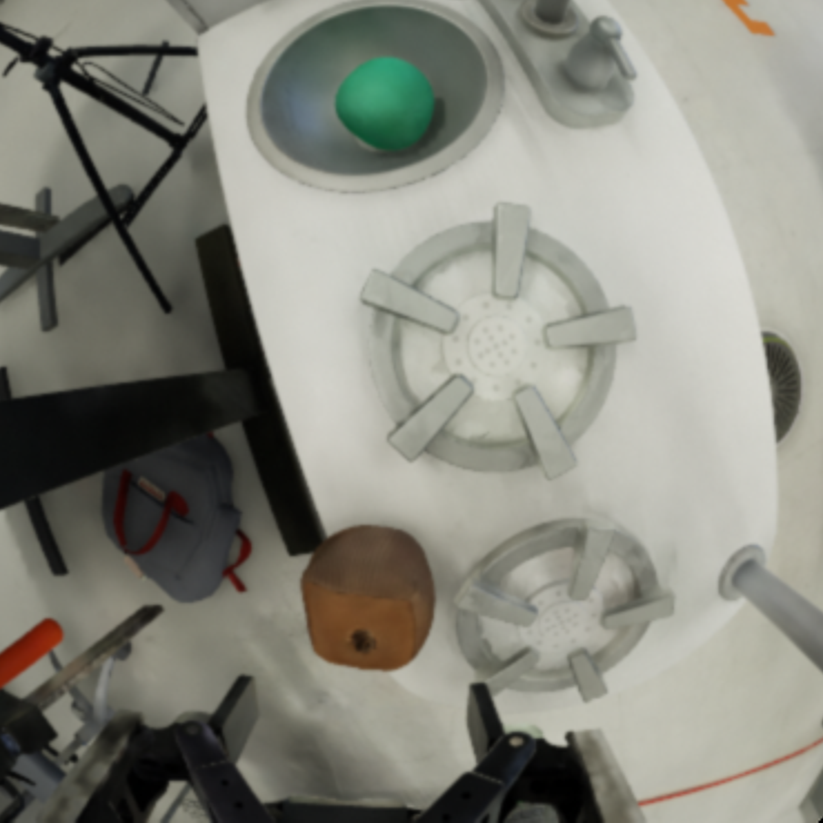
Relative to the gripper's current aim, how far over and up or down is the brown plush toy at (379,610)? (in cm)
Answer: right by 0.5 cm, up by 2.5 cm
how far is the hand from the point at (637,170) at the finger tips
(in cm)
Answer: 30.3 cm
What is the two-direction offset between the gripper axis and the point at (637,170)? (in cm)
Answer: right by 15.6 cm, up by 25.8 cm
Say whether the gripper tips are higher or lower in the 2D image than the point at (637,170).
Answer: lower
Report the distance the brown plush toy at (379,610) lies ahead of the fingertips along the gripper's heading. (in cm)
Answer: 3.0 cm
